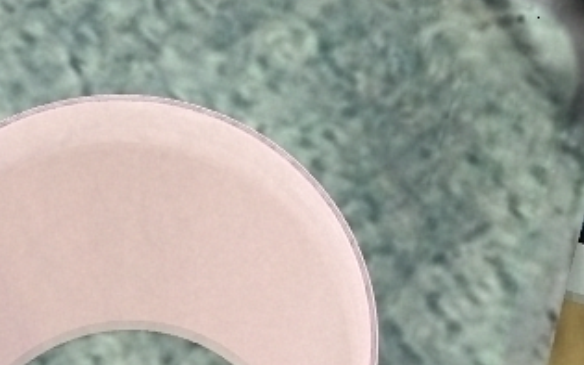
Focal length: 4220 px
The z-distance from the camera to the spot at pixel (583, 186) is 69.0 centimetres.
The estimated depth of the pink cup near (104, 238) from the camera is 65.6 centimetres.
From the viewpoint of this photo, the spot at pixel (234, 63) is 70.1 centimetres away.
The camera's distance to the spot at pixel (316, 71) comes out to 70.0 centimetres.
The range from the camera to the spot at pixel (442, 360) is 67.9 centimetres.
